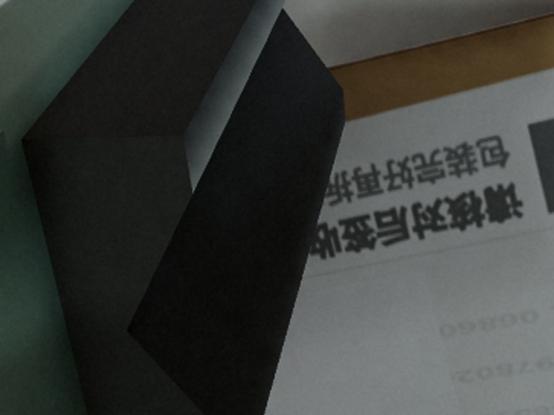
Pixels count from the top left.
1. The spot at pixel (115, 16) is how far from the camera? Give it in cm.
It's about 7.3 cm away.
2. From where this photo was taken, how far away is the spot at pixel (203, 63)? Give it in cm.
6.5 cm, roughly.
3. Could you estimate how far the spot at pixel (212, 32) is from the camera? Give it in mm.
69 mm from the camera.
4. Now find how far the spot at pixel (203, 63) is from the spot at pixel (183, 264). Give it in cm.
It's about 1.2 cm.
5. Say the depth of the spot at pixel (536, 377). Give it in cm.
Maybe 15.6 cm.
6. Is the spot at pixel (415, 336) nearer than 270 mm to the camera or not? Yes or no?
yes
